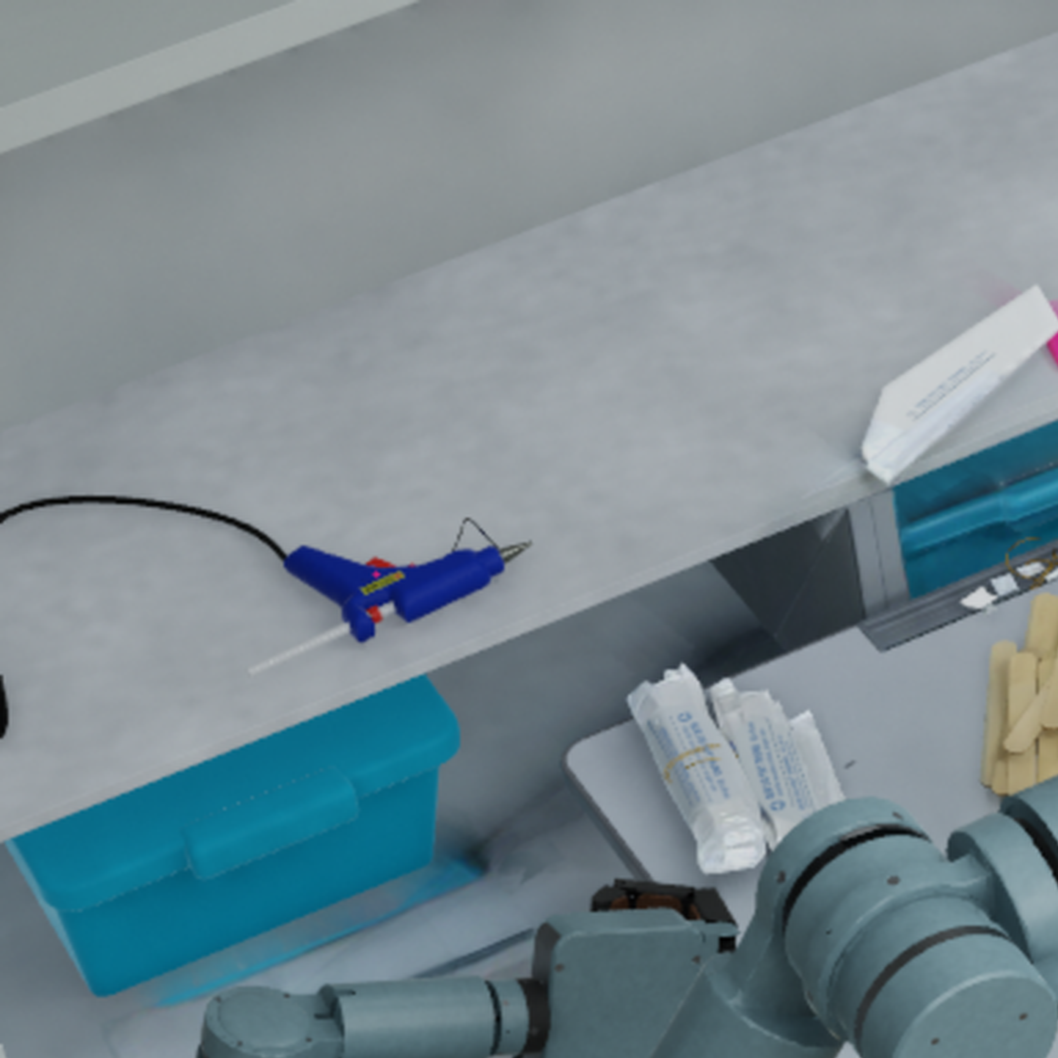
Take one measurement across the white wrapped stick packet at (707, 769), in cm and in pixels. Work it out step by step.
Physical size ≈ 5.0 cm
Opposite edges: (666, 787), (738, 756)
Apparent size = sqrt((738 - 666)^2 + (787 - 756)^2) = 78 px
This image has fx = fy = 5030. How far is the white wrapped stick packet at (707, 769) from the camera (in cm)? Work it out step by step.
Depth = focal length * physical size / apparent size = 5030 * 5.0 / 78 = 322.4 cm
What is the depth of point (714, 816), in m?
3.21
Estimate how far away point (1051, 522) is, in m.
3.57
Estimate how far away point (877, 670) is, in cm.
336.9
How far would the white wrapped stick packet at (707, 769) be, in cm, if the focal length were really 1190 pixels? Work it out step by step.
Depth = focal length * physical size / apparent size = 1190 * 5.0 / 78 = 76.3 cm
